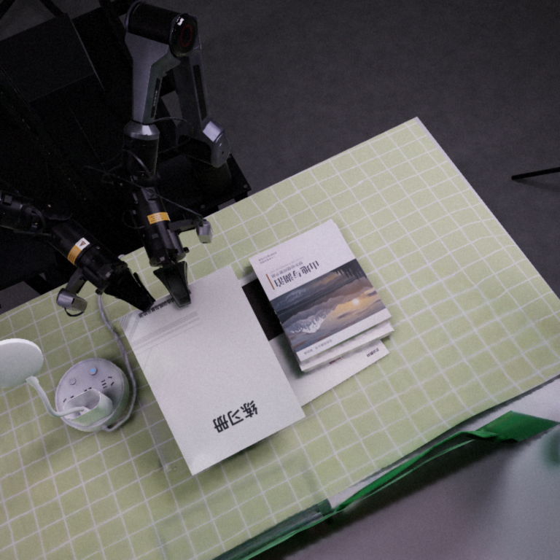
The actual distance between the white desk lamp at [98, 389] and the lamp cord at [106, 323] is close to 0.144m.
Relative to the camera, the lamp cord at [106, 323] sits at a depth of 1.129m.
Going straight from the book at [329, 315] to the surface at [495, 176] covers 1.285m.
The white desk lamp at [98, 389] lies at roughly 1.045m from the camera.
